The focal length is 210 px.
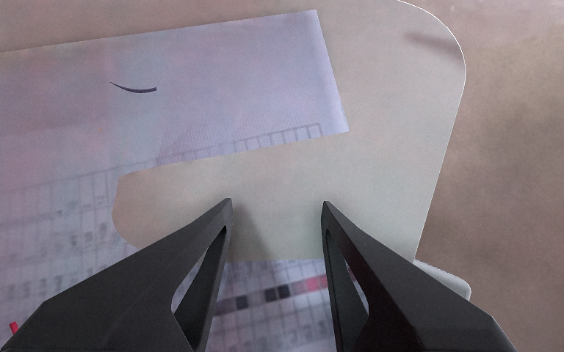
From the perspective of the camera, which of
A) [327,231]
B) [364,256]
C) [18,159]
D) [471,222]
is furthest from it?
[471,222]

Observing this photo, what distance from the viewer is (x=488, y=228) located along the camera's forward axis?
3.311 ft

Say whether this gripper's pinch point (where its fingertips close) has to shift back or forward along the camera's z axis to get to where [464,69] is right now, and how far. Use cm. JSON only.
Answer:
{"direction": "forward", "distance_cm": 2.1}

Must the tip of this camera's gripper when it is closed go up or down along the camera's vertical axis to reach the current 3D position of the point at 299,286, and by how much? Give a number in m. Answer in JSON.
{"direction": "down", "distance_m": 0.041}

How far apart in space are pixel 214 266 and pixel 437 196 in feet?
4.019

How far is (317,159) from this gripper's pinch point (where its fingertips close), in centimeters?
3.8

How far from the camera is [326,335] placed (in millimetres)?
109

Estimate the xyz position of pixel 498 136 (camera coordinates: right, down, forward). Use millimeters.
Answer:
(1101, -200, 1092)

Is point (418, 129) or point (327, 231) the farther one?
point (418, 129)

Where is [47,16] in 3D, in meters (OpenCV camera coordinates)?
(-0.161, -0.110, 0.147)

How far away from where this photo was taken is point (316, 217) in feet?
0.400

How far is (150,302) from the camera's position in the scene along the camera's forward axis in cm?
4.9

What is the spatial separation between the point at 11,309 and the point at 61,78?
13.2 cm

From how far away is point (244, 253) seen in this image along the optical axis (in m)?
0.118

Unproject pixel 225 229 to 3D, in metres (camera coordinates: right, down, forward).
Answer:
(-0.028, 0.026, 0.105)

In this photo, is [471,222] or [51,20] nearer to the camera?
[51,20]

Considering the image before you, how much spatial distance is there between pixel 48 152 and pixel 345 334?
0.614 feet

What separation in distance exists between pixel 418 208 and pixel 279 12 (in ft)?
0.508

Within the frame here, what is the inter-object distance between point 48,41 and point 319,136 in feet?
0.628

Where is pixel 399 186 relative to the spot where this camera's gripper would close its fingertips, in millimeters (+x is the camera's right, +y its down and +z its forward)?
(71, -11, 8)

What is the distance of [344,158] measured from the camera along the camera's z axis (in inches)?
5.04

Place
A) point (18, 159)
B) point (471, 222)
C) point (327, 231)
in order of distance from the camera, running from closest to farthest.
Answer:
1. point (327, 231)
2. point (18, 159)
3. point (471, 222)

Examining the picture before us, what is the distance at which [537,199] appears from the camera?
1.033 metres

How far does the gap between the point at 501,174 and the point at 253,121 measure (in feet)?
4.714

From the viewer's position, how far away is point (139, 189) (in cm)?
12.5

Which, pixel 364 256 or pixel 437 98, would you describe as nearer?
pixel 364 256

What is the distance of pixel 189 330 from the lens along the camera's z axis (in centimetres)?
8.3
